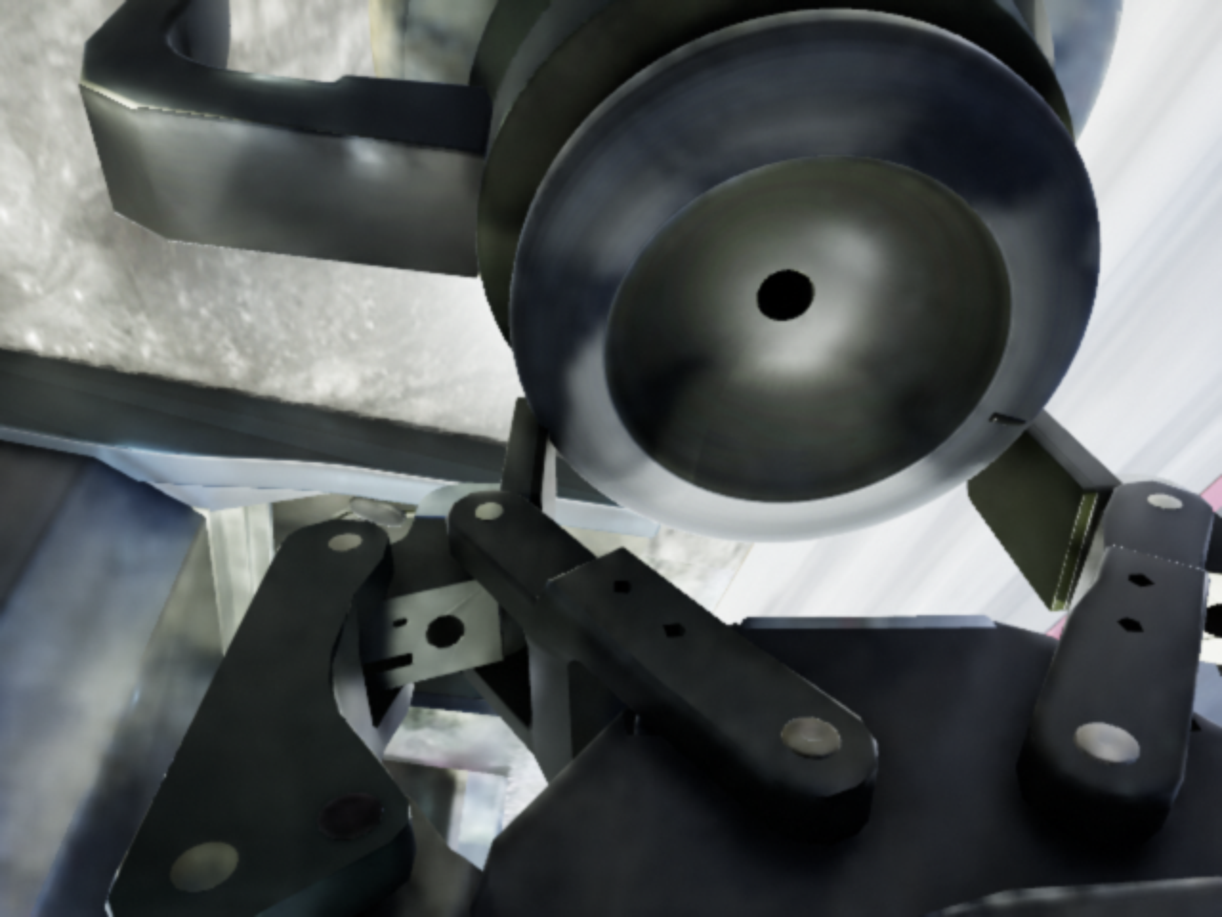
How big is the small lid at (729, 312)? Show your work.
Actual span ≈ 8.4 cm
Endpoints: (532, 411), (1072, 141)
Span in the image = √((1072 − 532)² + (411 − 141)²) = 604 px
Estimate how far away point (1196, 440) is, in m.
1.617
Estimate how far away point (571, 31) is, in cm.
12.7
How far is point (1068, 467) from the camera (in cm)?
13.5
